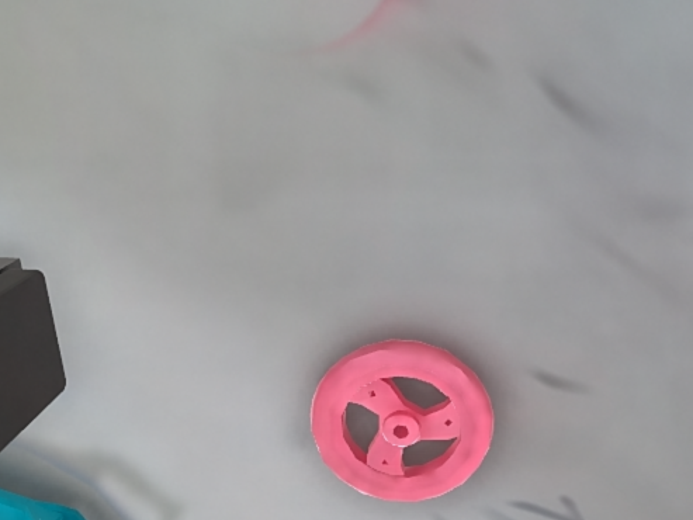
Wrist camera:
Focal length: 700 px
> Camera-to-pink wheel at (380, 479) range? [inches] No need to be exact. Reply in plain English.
The z-distance from the camera to the pink wheel at (380, 479) is 5 in.
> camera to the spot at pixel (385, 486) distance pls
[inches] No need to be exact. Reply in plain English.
From where the picture was taken, the spot at pixel (385, 486) is about 5 in away.
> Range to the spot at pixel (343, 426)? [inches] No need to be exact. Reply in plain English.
The scene depth at the spot at pixel (343, 426) is 5 in.
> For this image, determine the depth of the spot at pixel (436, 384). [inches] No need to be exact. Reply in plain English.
The distance between the lens and the spot at pixel (436, 384) is 4 in.
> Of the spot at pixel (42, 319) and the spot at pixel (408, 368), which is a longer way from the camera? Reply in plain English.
Given the spot at pixel (42, 319) and the spot at pixel (408, 368), the farther one from the lens is the spot at pixel (408, 368).
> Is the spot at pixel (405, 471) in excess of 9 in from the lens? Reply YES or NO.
NO
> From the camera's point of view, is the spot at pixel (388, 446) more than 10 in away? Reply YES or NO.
NO
